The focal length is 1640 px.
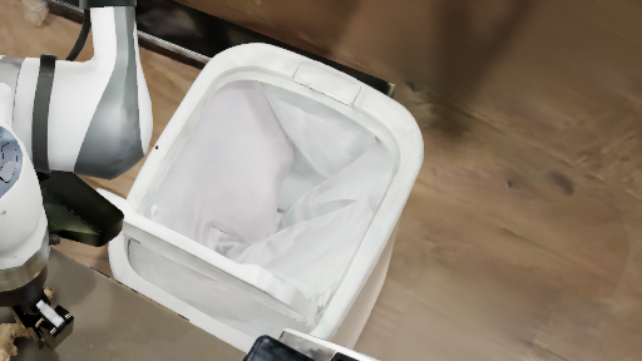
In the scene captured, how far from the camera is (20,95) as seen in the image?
139.2 centimetres

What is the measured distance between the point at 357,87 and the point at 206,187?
28.1cm

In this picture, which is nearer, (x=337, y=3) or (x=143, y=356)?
(x=143, y=356)

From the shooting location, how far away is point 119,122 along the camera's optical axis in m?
1.394

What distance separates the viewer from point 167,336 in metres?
1.665

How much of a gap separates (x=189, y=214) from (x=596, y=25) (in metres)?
0.901

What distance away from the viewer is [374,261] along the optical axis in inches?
81.35

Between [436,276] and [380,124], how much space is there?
0.577m

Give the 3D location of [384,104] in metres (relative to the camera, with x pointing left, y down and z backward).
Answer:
(-0.082, -0.098, -2.118)

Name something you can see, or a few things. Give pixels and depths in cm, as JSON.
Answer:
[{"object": "white bin", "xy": [300, 311], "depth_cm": 188.1}]

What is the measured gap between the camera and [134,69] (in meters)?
1.414

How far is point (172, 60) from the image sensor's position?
109.18 inches

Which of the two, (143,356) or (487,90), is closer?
(143,356)

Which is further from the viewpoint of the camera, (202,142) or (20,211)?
(202,142)

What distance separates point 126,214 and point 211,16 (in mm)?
946

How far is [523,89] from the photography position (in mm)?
2747

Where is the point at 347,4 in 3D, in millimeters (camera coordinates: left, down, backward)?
(-46, -302, -2806)

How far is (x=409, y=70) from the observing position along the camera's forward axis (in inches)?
108.72
